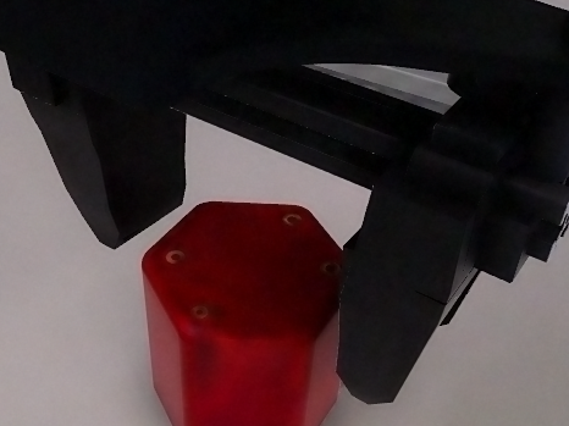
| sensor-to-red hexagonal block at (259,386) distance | 137 mm. |
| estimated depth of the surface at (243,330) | 129 mm. |
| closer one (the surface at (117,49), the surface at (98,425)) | The surface at (117,49). |
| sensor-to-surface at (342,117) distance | 104 mm. |
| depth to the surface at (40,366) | 172 mm. |
